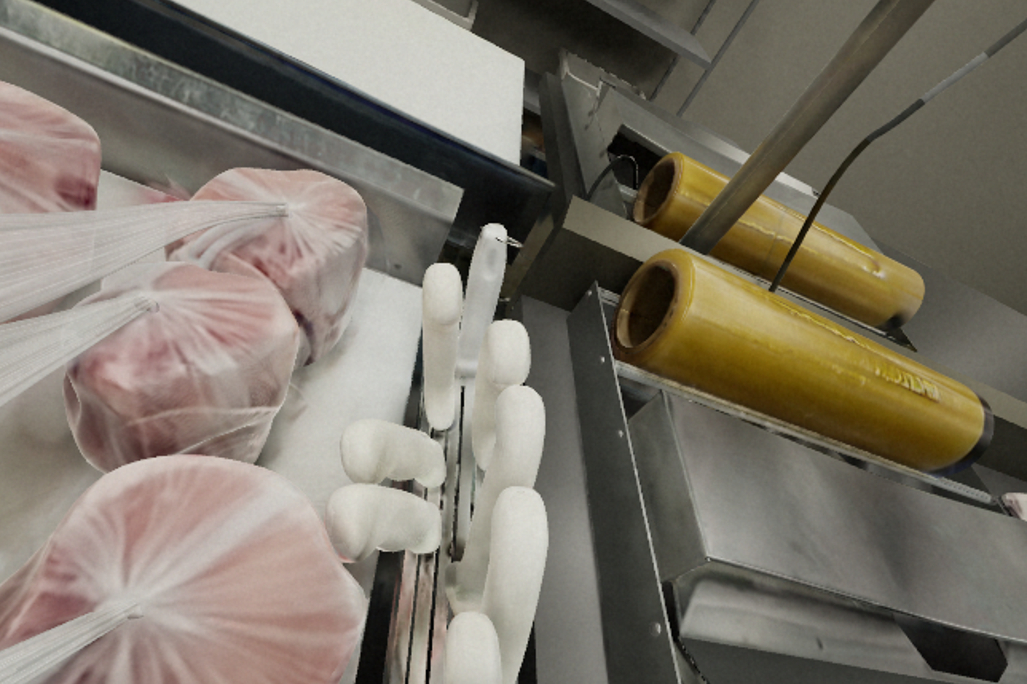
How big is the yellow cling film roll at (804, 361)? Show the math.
Real size ≈ 37.6 cm
Edge pixels: (622, 294), (993, 431)
Apparent size = sqrt((993 - 622)^2 + (431 - 294)^2) = 395 px
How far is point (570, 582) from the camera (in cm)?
33.5
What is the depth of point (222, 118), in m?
0.389
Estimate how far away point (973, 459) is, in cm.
49.5
